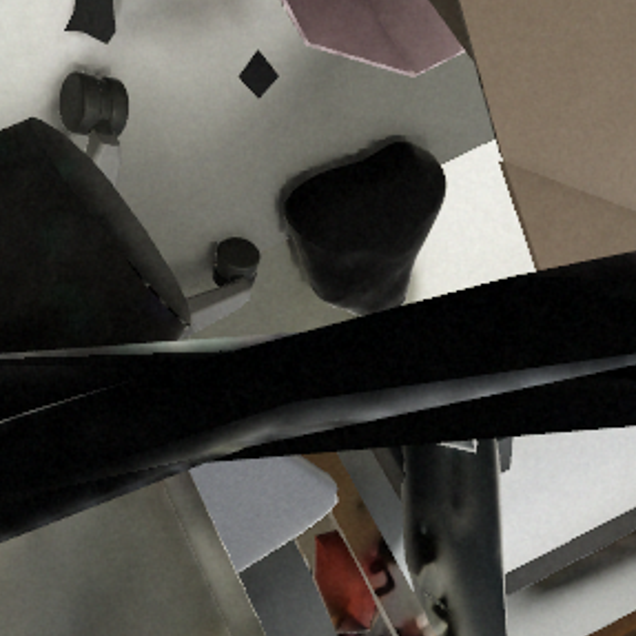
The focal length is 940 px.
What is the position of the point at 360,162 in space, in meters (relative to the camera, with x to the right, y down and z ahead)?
(0.057, -0.208, 1.345)

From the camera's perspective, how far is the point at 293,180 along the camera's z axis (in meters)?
1.354

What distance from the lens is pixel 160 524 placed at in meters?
0.160

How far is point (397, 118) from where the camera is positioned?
1358 millimetres

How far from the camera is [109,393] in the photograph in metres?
0.030

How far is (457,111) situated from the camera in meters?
1.408

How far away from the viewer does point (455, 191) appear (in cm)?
156.0

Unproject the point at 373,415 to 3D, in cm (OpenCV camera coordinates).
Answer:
(0.2, 0.3, 3.1)

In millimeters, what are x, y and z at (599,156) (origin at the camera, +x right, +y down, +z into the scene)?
(172, -96, 600)

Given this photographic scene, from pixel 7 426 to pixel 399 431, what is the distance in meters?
0.014

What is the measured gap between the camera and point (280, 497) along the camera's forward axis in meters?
1.084

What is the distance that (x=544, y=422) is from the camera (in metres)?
0.034

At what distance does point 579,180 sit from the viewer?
0.611 meters
